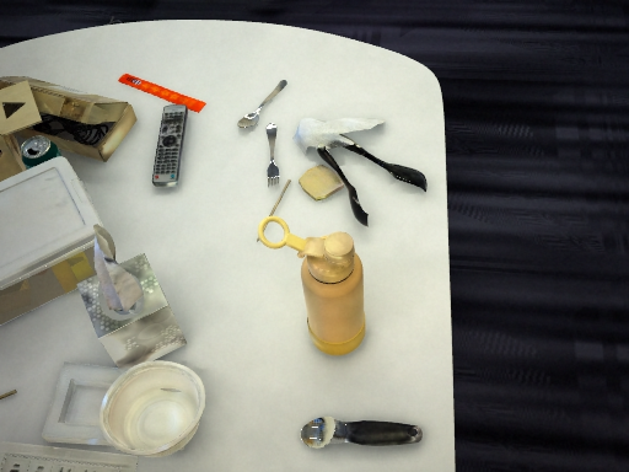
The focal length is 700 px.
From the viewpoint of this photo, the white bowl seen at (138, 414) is 3.5ft away.
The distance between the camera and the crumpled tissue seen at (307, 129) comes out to 4.5ft.
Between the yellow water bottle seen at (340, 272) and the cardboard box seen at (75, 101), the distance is 2.3ft.
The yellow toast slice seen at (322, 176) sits 4.4ft from the camera.
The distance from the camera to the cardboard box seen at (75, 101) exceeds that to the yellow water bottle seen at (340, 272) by 1.2ft.
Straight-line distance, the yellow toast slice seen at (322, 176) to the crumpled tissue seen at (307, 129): 0.3ft.
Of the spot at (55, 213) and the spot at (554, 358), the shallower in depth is the spot at (55, 213).
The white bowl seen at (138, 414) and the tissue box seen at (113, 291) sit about 0.6ft from each other.
